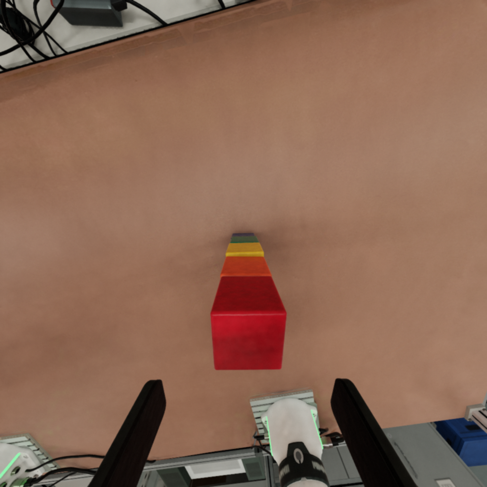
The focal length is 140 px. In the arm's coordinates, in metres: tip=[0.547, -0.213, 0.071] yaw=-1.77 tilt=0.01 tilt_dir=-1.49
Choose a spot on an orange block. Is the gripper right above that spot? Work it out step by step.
Orange block: at (255, 265)
Spot straight below the gripper: (246, 346)
Error right in the image ~ 0.012 m
Error up in the image ~ 0.027 m
Image right, in the arm's axes = (cos(yaw), sin(yaw)) = (cos(-1.77), sin(-1.77)) = (-0.198, -0.980)
Image up, in the arm's axes = (-sin(yaw), cos(yaw)) = (0.980, -0.198)
Move = error right * image right + error up * image up = 0.012 * (-0.198, -0.980) + 0.027 * (0.980, -0.198) = (0.024, -0.017) m
Goal = tip + move = (0.547, -0.213) + (0.024, -0.017) = (0.571, -0.230) m
Distance to move = sqrt(0.024**2 + (-0.017)**2) = 0.029 m
Lined up (within 0.02 m)? 0.029 >= 0.02, so no
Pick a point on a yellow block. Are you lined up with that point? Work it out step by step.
Yellow block: at (237, 251)
Spot straight below the gripper: (246, 346)
Error right in the image ~ -0.009 m
Error up in the image ~ 0.032 m
Image right, in the arm's axes = (cos(yaw), sin(yaw)) = (cos(-1.77), sin(-1.77)) = (-0.198, -0.980)
Image up, in the arm's axes = (-sin(yaw), cos(yaw)) = (0.980, -0.198)
Move = error right * image right + error up * image up = -0.009 * (-0.198, -0.980) + 0.032 * (0.980, -0.198) = (0.033, 0.002) m
Goal = tip + move = (0.547, -0.213) + (0.033, 0.002) = (0.580, -0.211) m
Distance to move = sqrt(0.033**2 + 0.002**2) = 0.033 m
Lined up (within 0.02 m)? 0.033 >= 0.02, so no
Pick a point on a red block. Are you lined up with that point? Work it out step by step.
Red block: at (248, 314)
Spot straight below the gripper: (246, 346)
Error right in the image ~ 0.001 m
Error up in the image ~ 0.026 m
Image right, in the arm's axes = (cos(yaw), sin(yaw)) = (cos(-1.77), sin(-1.77)) = (-0.198, -0.980)
Image up, in the arm's axes = (-sin(yaw), cos(yaw)) = (0.980, -0.198)
Move = error right * image right + error up * image up = 0.001 * (-0.198, -0.980) + 0.026 * (0.980, -0.198) = (0.025, -0.006) m
Goal = tip + move = (0.547, -0.213) + (0.025, -0.006) = (0.572, -0.219) m
Distance to move = sqrt(0.025**2 + (-0.006)**2) = 0.026 m
Lined up (within 0.02 m)? 0.026 >= 0.02, so no
